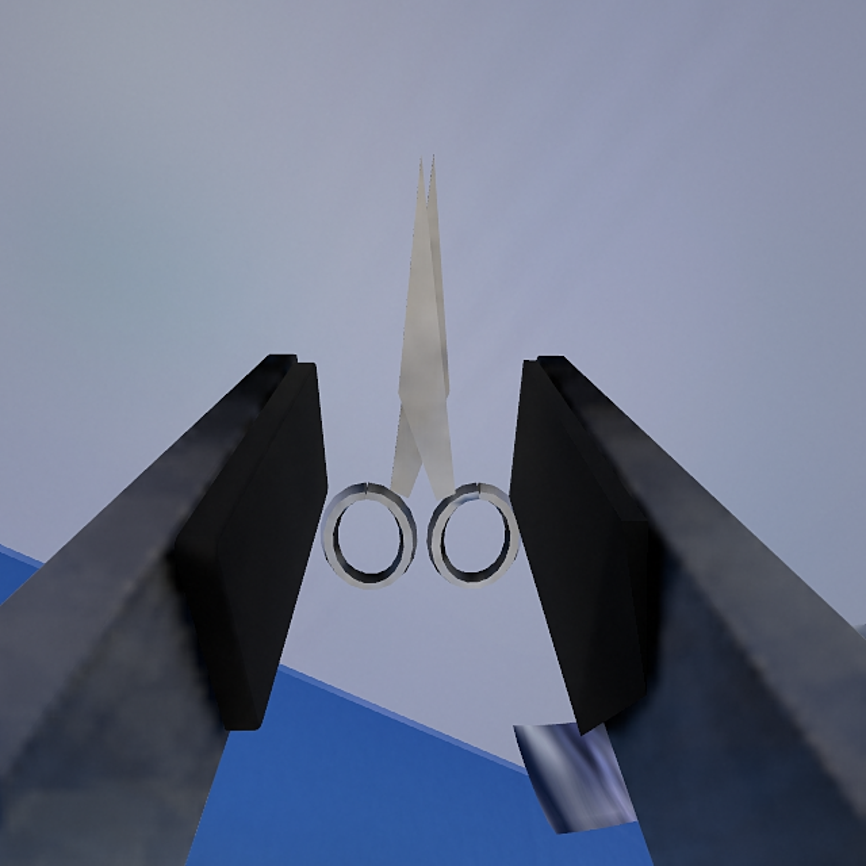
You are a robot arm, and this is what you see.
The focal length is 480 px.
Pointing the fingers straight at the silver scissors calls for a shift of 0cm to the right and 2cm up.
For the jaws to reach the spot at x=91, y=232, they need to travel 5cm to the left, 3cm up and 2cm forward.
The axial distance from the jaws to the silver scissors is 2cm.
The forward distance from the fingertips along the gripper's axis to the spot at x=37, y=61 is 2cm.
